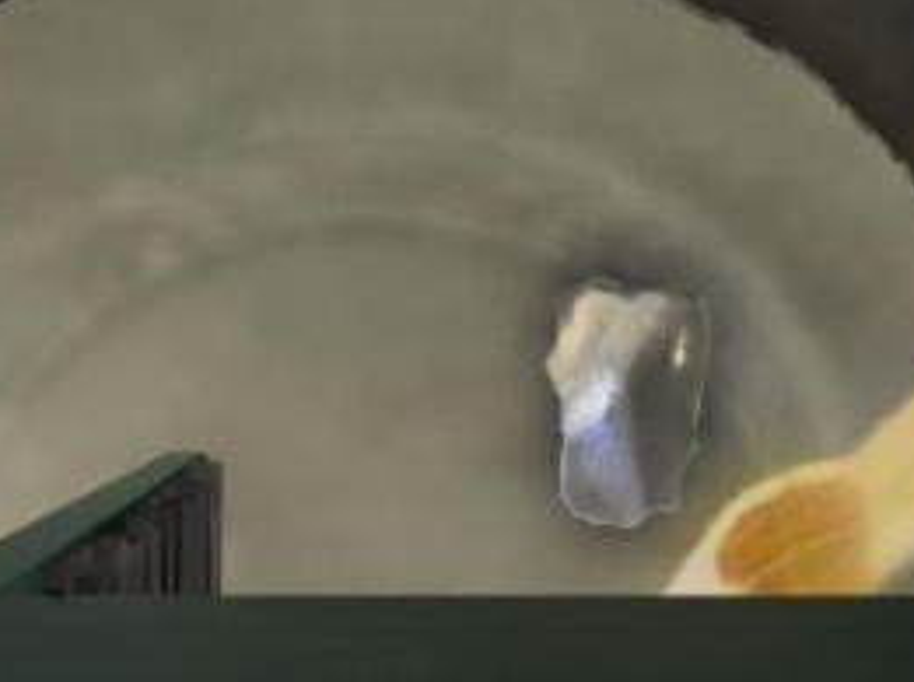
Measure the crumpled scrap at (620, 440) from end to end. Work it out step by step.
Physical span ≈ 4.1 cm
Endpoints: (612, 524), (635, 287)
Apparent span = √((635 − 612)² + (524 − 287)²) = 238 px
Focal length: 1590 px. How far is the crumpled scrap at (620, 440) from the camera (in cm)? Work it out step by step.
Distance from the camera = focal length × physical span / apparent span = 1590 × 4.1 / 238 = 27.4 cm
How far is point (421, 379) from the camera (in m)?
0.272
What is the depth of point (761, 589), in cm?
28.8
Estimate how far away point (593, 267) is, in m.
0.270
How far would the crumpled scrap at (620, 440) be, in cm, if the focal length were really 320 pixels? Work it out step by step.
Distance from the camera = focal length × physical span / apparent span = 320 × 4.1 / 238 = 5.5 cm
